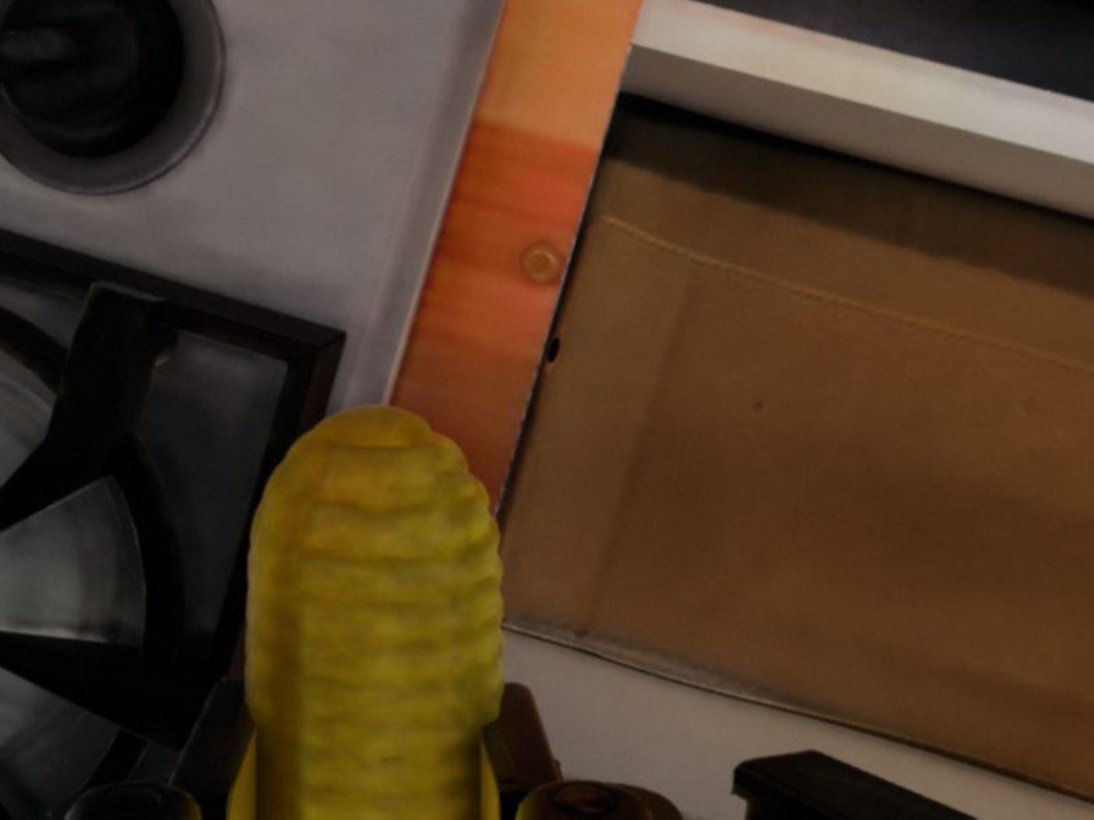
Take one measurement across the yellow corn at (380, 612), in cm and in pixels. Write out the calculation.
True size ~ 3.0 cm
Edge pixels: (246, 612), (502, 612)
Size in pixels = 502 - 246 = 256 px
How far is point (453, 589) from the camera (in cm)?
12.0
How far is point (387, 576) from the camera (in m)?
0.116
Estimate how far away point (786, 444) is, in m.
0.291
